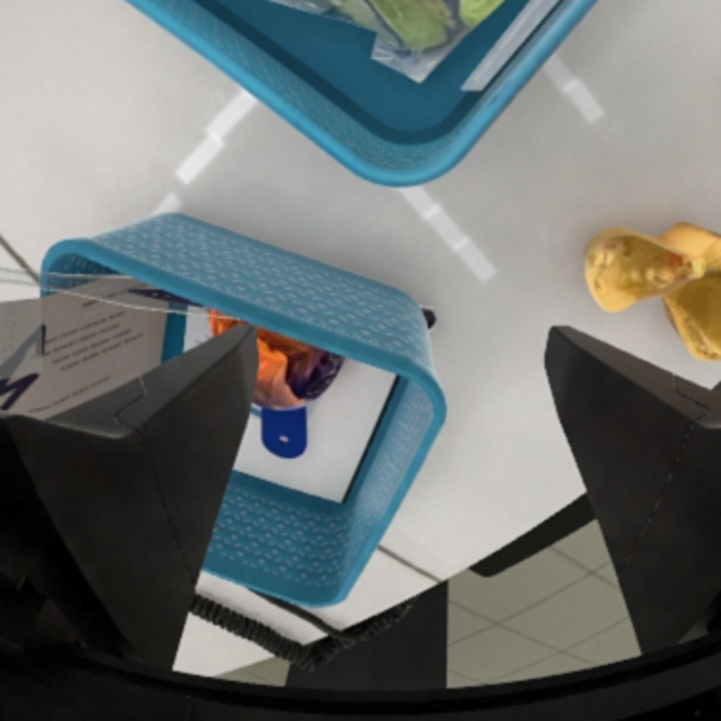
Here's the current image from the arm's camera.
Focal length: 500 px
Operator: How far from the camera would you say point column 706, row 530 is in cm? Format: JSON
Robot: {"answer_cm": 5.7}
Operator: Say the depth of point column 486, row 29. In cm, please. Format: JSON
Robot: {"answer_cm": 14.8}
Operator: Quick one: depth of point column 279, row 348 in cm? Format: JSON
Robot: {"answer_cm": 21.9}
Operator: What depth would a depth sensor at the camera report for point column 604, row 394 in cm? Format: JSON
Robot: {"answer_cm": 8.4}
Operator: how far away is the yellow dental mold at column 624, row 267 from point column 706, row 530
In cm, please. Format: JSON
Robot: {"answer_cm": 12.6}
